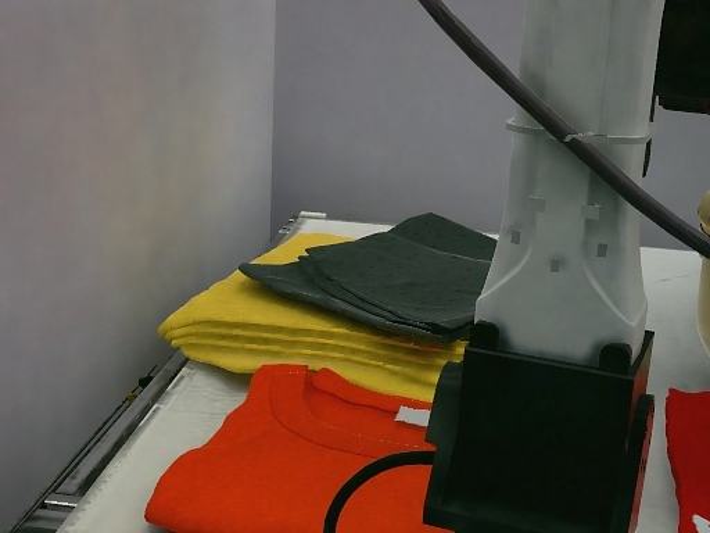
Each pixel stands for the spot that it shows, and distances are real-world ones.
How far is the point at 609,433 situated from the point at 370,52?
32.94 inches

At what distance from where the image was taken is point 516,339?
0.468 metres

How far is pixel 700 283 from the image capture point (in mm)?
847

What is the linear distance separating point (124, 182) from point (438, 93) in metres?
0.489

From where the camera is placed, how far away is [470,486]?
19.88 inches

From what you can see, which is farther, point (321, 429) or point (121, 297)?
point (121, 297)

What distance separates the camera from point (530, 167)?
45.2 centimetres

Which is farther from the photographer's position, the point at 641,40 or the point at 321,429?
the point at 321,429

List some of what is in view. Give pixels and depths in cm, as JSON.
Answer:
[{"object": "dark folded cloth", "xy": [416, 275], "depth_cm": 94.3}]

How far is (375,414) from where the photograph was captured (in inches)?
29.99

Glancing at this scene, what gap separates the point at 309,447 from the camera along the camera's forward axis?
700 mm

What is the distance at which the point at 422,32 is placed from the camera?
1.225 m

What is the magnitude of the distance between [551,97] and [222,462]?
1.062ft

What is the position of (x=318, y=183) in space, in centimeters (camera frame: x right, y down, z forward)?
(-4.0, -9.0, 129.5)

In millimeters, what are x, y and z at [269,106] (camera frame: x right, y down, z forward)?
(-90, -169, 1260)

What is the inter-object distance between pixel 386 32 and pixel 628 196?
82.8cm

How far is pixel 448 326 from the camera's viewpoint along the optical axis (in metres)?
0.818

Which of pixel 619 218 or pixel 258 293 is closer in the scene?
pixel 619 218
